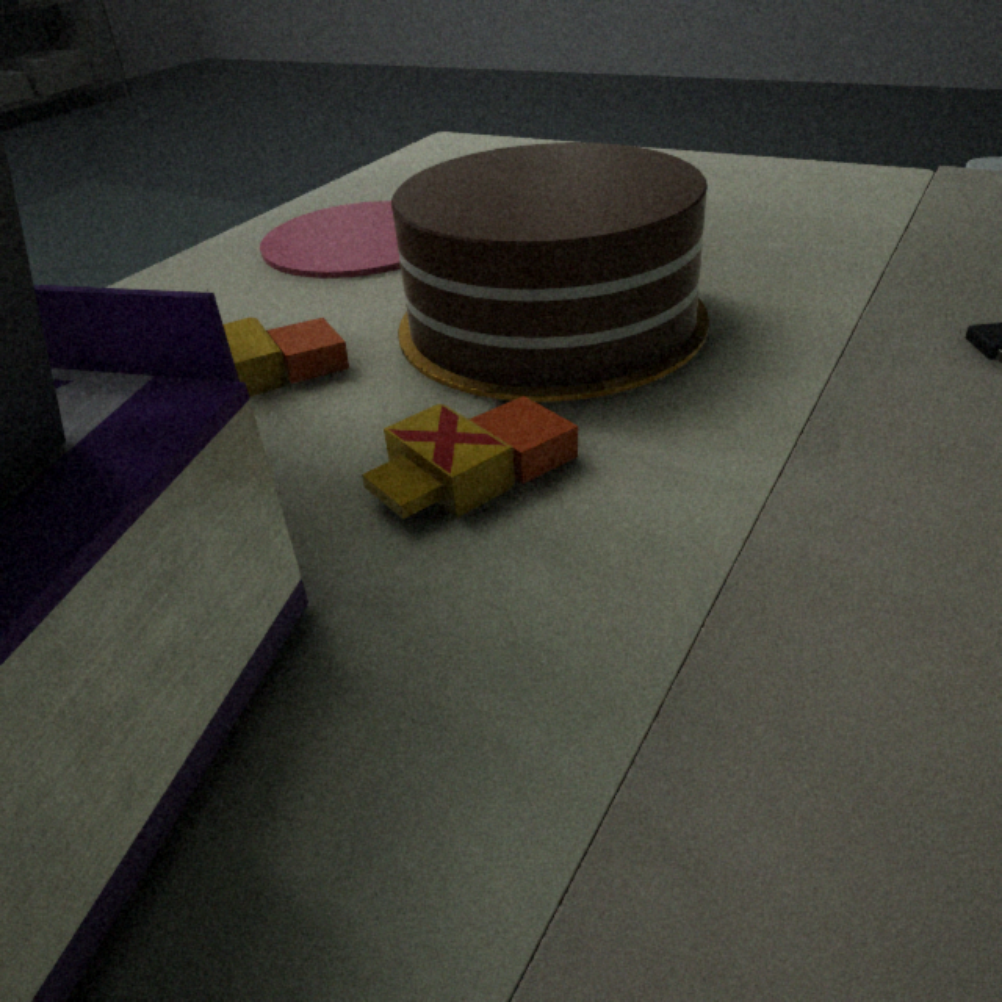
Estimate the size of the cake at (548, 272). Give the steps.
Real span ≈ 12.9 cm
Endpoints: (402, 274), (699, 270)
Span in the image = sqrt((699 - 402)^2 + (274 - 270)^2) = 297 px
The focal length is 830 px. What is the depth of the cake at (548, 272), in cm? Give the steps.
Distance from the camera = focal length * real span / span in the image = 830 * 12.9 / 297 = 36.1 cm
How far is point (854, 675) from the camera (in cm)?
22.8
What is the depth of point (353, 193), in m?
0.608
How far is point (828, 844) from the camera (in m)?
0.190
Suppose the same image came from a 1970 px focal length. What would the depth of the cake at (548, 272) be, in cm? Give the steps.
Distance from the camera = focal length * real span / span in the image = 1970 * 12.9 / 297 = 85.6 cm
